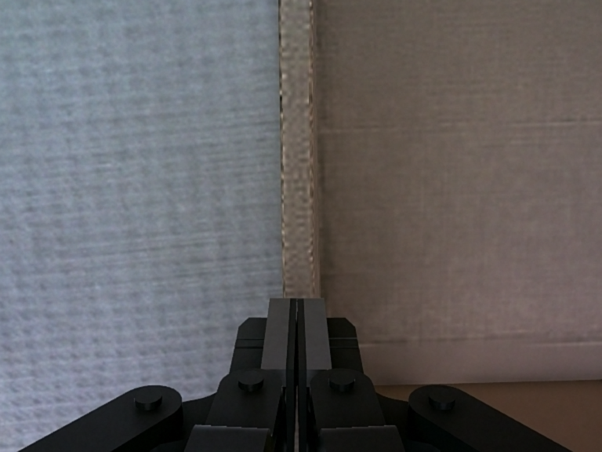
**am I lined up on point (176, 176) to within 40 mm
True or false?**
False

**Checking alignment with point (91, 92): does the arm go left or right?**
left

**How far across, left or right, is point (157, 265) from the jaws? Answer in millimetres. Just the number. Positive means right.**
-71

**How deep is point (176, 176) relative to the fingertips, in the gripper's pointing direction? Answer in millimetres. Just the number.**
181

**Give the up/down error between the gripper's forward axis and point (91, 92), measured in the wrist camera view. Answer in millimetres. Just the number. Use signs: + is up.**
33

